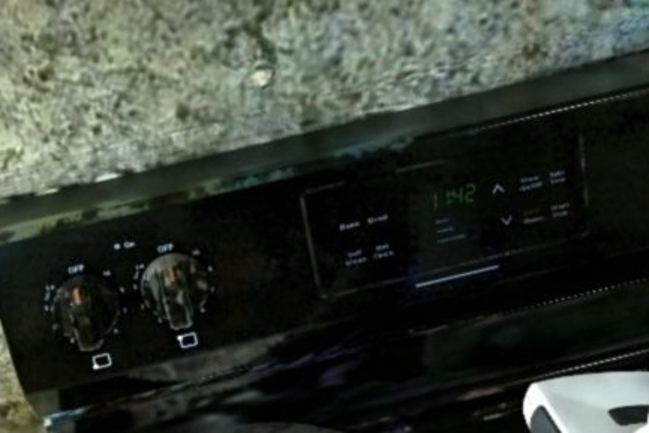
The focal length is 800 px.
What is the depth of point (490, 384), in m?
0.758
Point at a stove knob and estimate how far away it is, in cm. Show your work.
Location: (162, 292)
Endpoints: (145, 271), (202, 304)
Size in pixels = sqrt((202 - 145)**2 + (304 - 271)**2) = 66 px
Actual size ~ 5.4 cm
Distance from the camera = focal length * actual size / size in pixels = 800 * 5.4 / 66 = 65.5 cm
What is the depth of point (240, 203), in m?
0.633
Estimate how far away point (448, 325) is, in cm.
72.6
